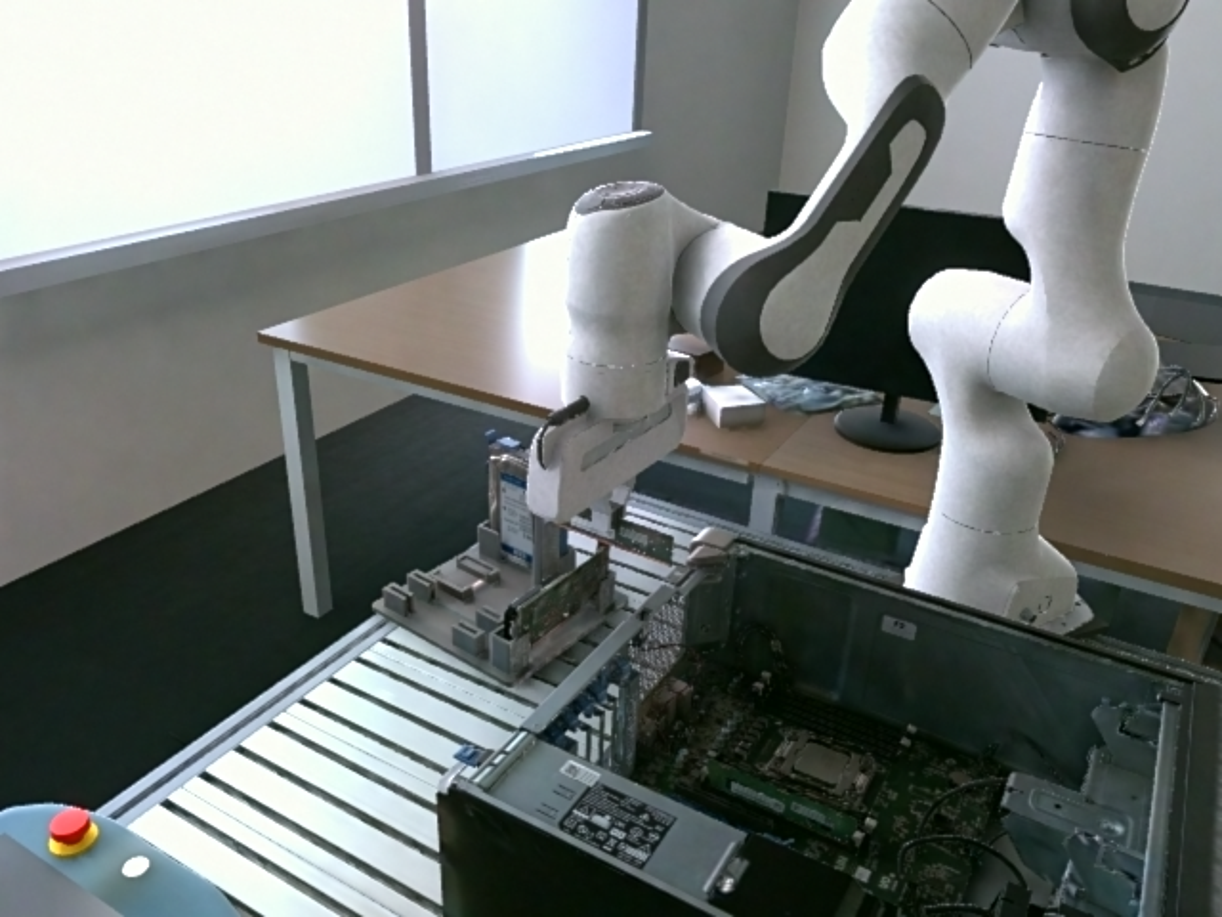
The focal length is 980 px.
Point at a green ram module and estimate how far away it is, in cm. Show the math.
Position in the image: (800, 809)
Opposite edges: (706, 768), (853, 832)
Span in pixels = √((853 − 706)² + (832 − 768)²) = 160 px
True span ≈ 13.2 cm
Depth = focal length × true span / span in pixels = 980 × 13.2 / 160 = 80.8 cm
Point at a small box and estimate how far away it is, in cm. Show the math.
Position in the image: (724, 411)
Opposite edges: (701, 406), (765, 406)
Span in pixels = 765 − 701 = 64 px
True span ≈ 12.6 cm
Depth = focal length × true span / span in pixels = 980 × 12.6 / 64 = 192.9 cm
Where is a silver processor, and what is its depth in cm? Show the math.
Position in the image: (816, 755)
Opposite edges: (796, 755), (847, 776)
Span in pixels = √((847 − 796)² + (776 − 755)²) = 55 px
True span ≈ 4.7 cm
Depth = focal length × true span / span in pixels = 980 × 4.7 / 55 = 83.7 cm
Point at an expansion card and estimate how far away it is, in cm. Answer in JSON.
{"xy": [550, 600], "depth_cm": 104.4}
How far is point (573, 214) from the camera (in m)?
0.760
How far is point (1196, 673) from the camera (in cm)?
108.7
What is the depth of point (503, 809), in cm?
64.1
